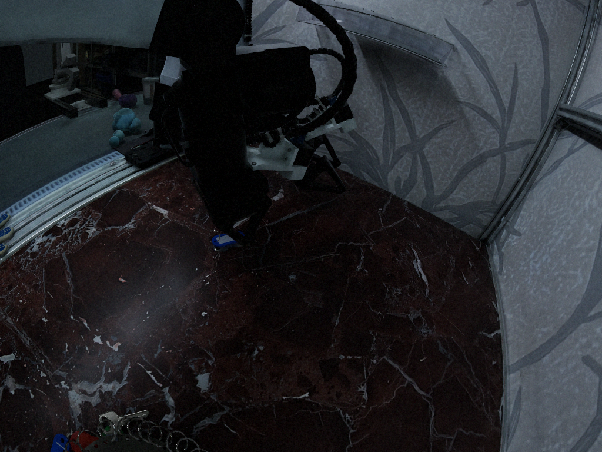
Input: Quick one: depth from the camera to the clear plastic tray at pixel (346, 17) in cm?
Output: 41.0 cm
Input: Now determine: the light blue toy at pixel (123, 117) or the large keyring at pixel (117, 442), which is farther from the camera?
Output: the light blue toy
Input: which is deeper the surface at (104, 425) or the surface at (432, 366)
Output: the surface at (432, 366)
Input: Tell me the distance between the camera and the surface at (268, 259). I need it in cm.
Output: 35.1 cm
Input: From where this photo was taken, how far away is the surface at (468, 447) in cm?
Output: 18.2 cm
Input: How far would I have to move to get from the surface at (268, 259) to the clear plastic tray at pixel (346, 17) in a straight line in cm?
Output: 49.0 cm
